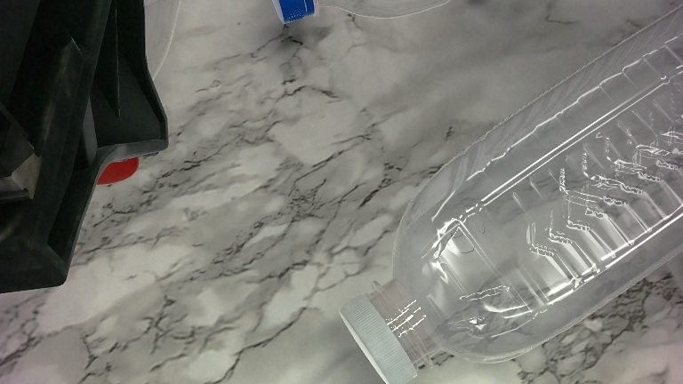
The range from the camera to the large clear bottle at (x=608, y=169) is 29.1 cm.
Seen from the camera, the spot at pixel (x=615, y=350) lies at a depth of 34.7 cm.
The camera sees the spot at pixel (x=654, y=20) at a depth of 40.2 cm.
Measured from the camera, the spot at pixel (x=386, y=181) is 37.5 cm away.
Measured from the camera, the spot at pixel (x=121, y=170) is 24.2 cm away.
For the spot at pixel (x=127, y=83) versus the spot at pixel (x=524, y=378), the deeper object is the spot at pixel (x=524, y=378).
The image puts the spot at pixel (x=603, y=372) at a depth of 34.4 cm.
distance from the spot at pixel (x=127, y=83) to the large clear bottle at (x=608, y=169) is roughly 17.7 cm
